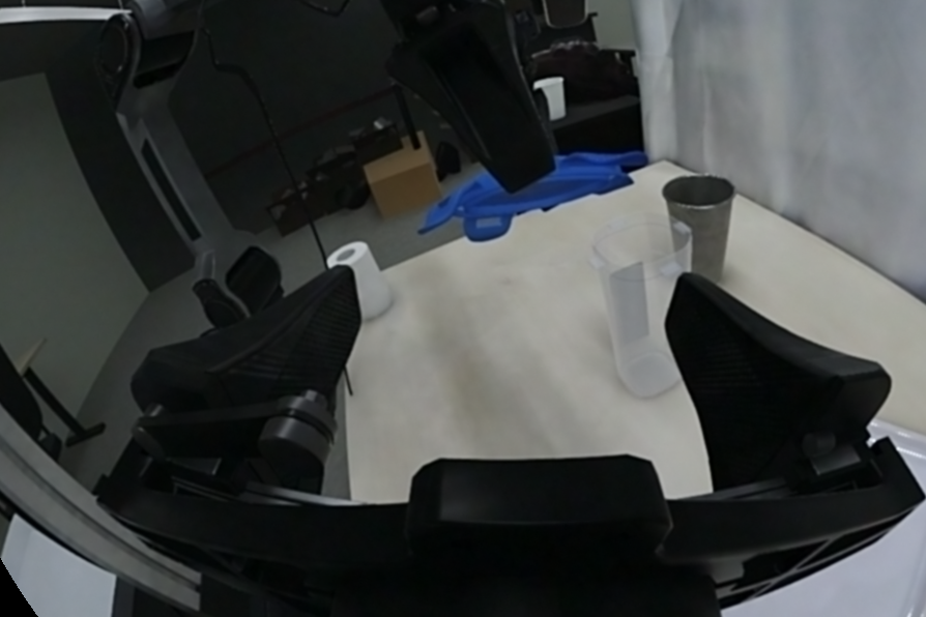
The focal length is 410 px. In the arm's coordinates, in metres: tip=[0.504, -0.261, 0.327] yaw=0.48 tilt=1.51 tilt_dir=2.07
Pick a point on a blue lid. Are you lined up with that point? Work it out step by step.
Blue lid: at (569, 176)
Where the gripper would land if lowered vertically: (599, 548)
Gap right in the image: about 0.025 m (measured in the arm's xy plane; from this camera angle, the point appears left of the landing spot)
Gap up in the image: about 0.066 m
Image right, in the arm's axes = (cos(yaw), sin(yaw)) = (cos(0.48), sin(0.48)) = (0.887, 0.462)
Image up, in the arm's axes = (-sin(yaw), cos(yaw)) = (-0.462, 0.887)
Move = gap right * image right + gap up * image up = 0.025 * (0.887, 0.462) + 0.066 * (-0.462, 0.887) = (-0.008, 0.070) m
New position = tip + move = (0.504, -0.261) + (-0.008, 0.070) = (0.496, -0.191) m
Length of the move = sqrt((-0.008)^2 + 0.070^2) = 0.070 m
Lined up (within 0.02 m)? 0.070 >= 0.02, so no
